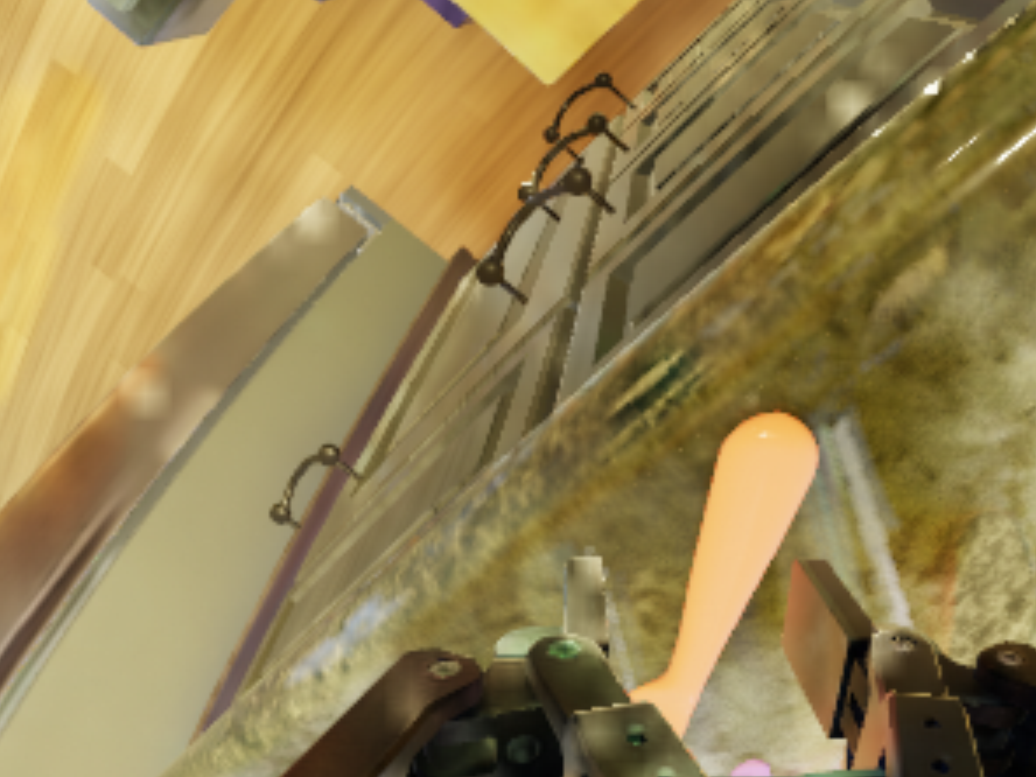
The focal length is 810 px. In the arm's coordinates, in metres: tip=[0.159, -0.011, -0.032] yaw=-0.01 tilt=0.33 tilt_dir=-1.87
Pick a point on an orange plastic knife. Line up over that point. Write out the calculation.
Orange plastic knife: at (775, 467)
Going straight down, the gripper lands at: (688, 499)
Offset right in the image ~ 0.019 m
Offset up in the image ~ 0.016 m
Image right, in the arm's axes = (cos(yaw), sin(yaw)) = (cos(-0.01), sin(-0.01)) = (1.000, -0.010)
Image up, in the arm's axes = (-sin(yaw), cos(yaw)) = (0.010, 1.000)
Move = offset right * image right + offset up * image up = 0.019 * (1.000, -0.010) + 0.016 * (0.010, 1.000) = (0.019, 0.016) m
New position = tip + move = (0.159, -0.011) + (0.019, 0.016) = (0.178, 0.005) m
Distance to move = sqrt(0.019**2 + 0.016**2) = 0.025 m
Already lined up (within 0.02 m)? 0.025 >= 0.02, so no
